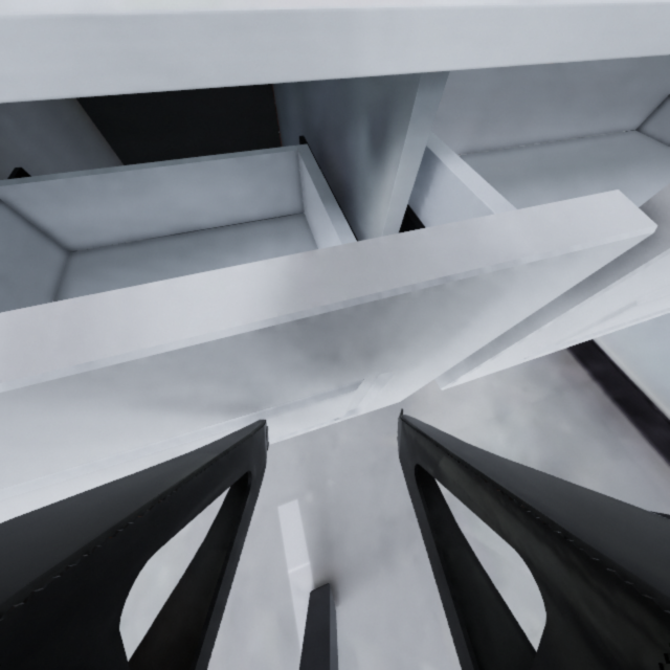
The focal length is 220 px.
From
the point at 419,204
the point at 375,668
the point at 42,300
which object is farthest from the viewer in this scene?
the point at 375,668

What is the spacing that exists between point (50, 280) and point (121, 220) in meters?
0.106

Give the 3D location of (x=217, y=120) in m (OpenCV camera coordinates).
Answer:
(-0.270, -0.490, 0.506)

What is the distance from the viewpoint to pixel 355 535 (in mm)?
596

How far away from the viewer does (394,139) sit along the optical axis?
13.5 centimetres

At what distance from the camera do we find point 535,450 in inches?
27.63

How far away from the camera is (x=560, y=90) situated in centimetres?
30.1

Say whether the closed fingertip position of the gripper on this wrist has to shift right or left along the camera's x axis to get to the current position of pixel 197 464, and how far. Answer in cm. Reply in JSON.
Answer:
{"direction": "left", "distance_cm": 2.8}

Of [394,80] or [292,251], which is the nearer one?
[394,80]

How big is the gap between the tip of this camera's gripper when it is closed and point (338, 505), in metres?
0.697

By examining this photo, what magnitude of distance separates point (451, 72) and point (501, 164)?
14.4 centimetres

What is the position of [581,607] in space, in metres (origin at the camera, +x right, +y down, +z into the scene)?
(0.028, 0.030, 0.025)

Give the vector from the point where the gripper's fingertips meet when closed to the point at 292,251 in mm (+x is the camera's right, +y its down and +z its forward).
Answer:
(-58, -153, 218)

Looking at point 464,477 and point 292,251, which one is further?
point 292,251

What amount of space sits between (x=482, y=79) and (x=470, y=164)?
0.085m

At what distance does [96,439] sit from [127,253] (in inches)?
13.57

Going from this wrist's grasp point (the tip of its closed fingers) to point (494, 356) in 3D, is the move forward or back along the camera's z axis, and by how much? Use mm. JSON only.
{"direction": "forward", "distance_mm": 33}

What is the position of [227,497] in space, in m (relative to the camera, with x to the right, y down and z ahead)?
(-0.033, 0.050, 0.067)

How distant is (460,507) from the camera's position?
63.0cm

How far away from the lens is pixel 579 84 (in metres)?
0.301

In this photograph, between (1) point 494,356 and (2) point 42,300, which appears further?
(2) point 42,300

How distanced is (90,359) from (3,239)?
0.373 metres

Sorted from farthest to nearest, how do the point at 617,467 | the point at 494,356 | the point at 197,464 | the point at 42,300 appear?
1. the point at 617,467
2. the point at 42,300
3. the point at 494,356
4. the point at 197,464

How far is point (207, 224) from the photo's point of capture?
0.318 meters

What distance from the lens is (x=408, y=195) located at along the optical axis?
6.17 inches

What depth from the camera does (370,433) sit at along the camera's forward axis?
0.713 meters

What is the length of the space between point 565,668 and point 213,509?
823 millimetres
